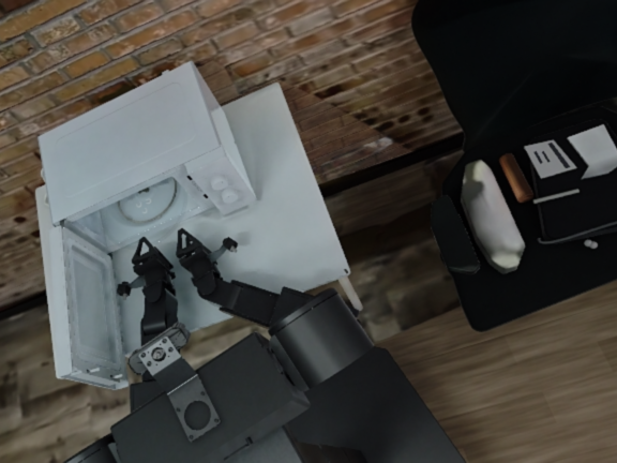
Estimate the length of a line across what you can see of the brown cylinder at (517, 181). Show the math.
True span ~ 14.2 cm
Edges: (504, 155), (527, 201)
Span in the image = sqrt((527 - 504)**2 + (201 - 155)**2) = 51 px
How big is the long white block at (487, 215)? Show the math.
True span ~ 31.6 cm
Edges: (465, 166), (512, 271)
Span in the image = sqrt((512 - 465)**2 + (271 - 166)**2) = 115 px
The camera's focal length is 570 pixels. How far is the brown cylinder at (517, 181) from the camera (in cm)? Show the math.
Distance from the camera = focal length * true span / span in the image = 570 * 14.2 / 51 = 158.7 cm
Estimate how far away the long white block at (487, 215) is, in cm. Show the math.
Distance from the camera = focal length * true span / span in the image = 570 * 31.6 / 115 = 156.6 cm
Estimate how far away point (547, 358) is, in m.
1.814
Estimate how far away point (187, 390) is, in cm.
82.1
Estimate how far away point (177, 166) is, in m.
1.297
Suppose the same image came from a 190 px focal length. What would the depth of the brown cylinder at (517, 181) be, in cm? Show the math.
Distance from the camera = focal length * true span / span in the image = 190 * 14.2 / 51 = 52.9 cm
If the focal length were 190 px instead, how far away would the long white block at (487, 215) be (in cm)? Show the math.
Distance from the camera = focal length * true span / span in the image = 190 * 31.6 / 115 = 52.2 cm
